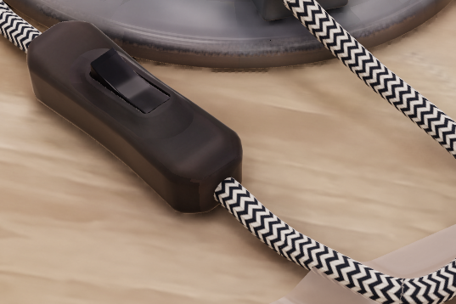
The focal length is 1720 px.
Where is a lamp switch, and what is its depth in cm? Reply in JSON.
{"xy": [118, 104], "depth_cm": 38.9}
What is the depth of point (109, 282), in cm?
36.9
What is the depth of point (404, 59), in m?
0.436
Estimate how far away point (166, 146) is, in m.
0.381
